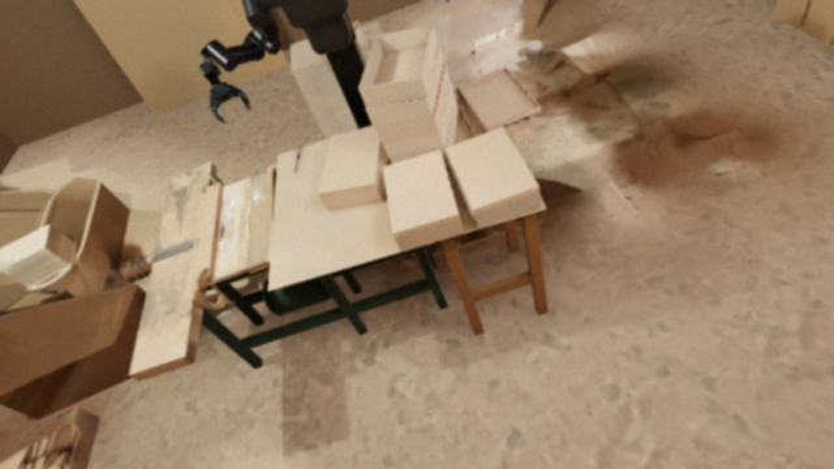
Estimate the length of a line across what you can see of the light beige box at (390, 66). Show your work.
Real size ≈ 26.6 cm
Edges: (363, 71), (435, 60)
Size in pixels = √((435 - 363)² + (71 - 60)²) = 73 px
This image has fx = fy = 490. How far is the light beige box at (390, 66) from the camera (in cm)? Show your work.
Distance = focal length × real size / size in pixels = 490 × 26.6 / 73 = 178.5 cm
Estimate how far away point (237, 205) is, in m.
2.173
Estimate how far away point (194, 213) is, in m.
2.264
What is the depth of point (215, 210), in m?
2.142
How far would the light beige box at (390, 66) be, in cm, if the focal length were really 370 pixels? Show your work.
Distance = focal length × real size / size in pixels = 370 × 26.6 / 73 = 134.8 cm
